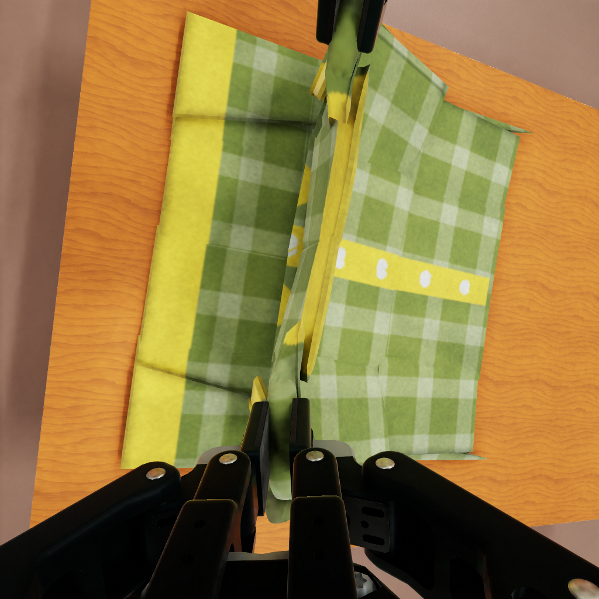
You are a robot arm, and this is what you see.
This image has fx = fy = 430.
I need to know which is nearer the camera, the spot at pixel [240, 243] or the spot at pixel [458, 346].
the spot at pixel [240, 243]

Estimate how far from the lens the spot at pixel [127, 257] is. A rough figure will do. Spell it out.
twenty-four centimetres

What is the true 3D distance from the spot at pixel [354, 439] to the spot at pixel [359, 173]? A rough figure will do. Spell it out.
sixteen centimetres

